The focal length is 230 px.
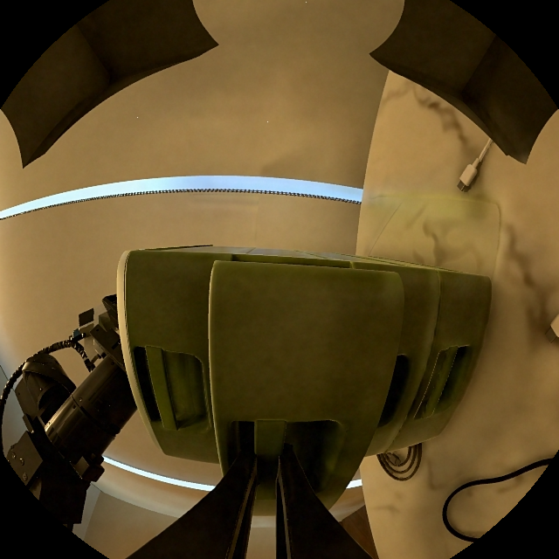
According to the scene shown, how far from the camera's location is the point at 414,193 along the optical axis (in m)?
0.222

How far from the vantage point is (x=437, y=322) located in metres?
0.113

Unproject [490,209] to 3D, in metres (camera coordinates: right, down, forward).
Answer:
(0.167, -0.056, 0.116)

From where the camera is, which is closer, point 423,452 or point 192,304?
point 192,304

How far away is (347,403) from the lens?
6.4cm

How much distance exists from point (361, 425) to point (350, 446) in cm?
1.2

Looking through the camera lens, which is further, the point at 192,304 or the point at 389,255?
the point at 389,255

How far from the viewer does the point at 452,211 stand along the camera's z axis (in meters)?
0.162

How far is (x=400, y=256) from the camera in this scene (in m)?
0.258

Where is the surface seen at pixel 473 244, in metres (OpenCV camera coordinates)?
(0.163, -0.030, 0.138)

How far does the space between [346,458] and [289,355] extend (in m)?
0.058

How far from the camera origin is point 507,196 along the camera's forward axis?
0.096 meters

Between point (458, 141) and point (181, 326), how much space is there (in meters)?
0.268

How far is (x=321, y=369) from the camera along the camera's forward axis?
2.46 inches

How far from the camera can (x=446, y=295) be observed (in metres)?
0.111

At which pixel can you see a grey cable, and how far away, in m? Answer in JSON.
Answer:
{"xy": [392, 458], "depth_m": 0.186}

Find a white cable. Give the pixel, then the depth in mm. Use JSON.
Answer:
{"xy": [468, 172], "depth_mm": 127}

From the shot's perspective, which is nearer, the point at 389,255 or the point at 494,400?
the point at 494,400

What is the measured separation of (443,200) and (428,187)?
3.0 centimetres
